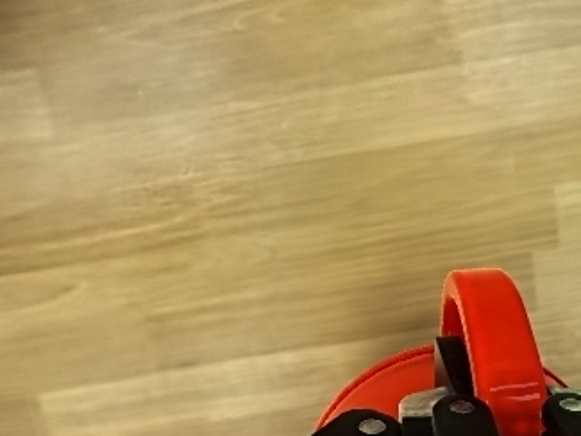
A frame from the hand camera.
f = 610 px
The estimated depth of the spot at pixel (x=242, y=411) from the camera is 27 cm.
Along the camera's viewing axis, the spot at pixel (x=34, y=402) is 28 cm out.
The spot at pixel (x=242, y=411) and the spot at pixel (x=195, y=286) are 6 cm apart.
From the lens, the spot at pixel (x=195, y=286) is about 26 cm away.
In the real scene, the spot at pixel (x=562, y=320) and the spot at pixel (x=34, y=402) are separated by 23 cm, point to point.
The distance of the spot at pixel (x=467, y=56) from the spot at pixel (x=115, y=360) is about 20 cm.
